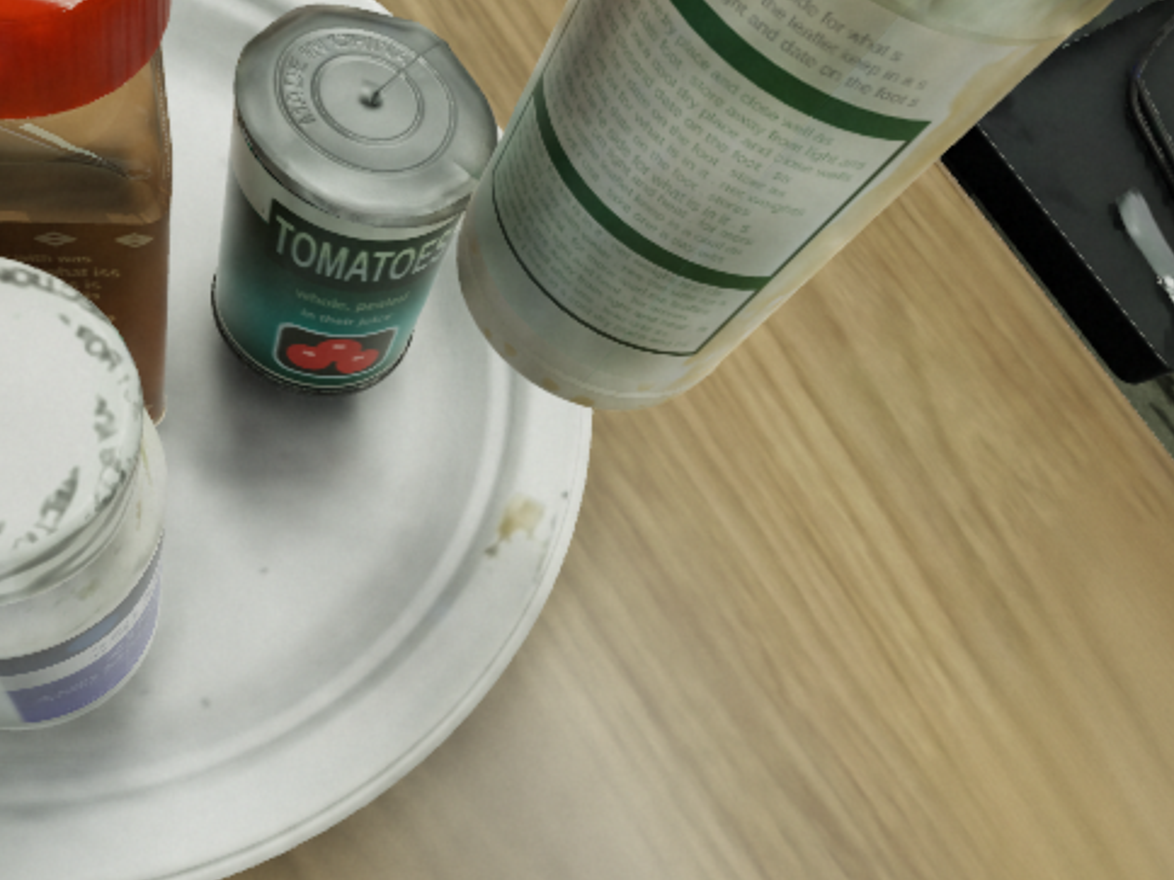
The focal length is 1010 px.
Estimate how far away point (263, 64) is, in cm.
16.2
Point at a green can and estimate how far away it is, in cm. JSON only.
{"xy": [326, 88], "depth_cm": 16.4}
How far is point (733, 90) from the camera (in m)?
0.09
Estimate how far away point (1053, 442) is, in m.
0.27
